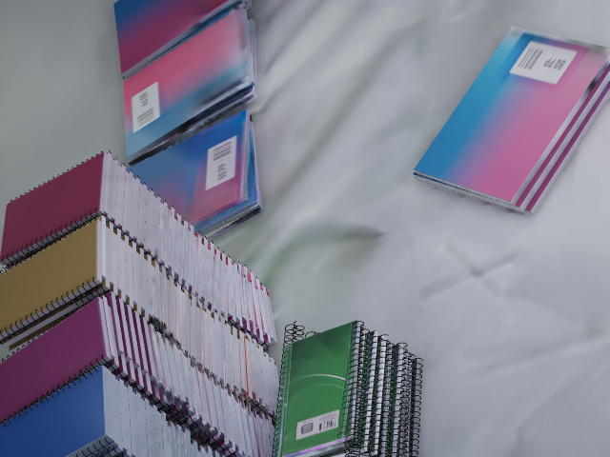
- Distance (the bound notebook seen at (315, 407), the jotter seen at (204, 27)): 2.6 ft
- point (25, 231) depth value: 6.2 ft
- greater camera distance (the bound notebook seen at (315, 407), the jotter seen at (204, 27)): the jotter
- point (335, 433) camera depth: 5.8 ft
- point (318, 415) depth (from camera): 5.9 ft
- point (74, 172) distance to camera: 6.2 ft
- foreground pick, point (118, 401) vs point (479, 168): point (118, 401)
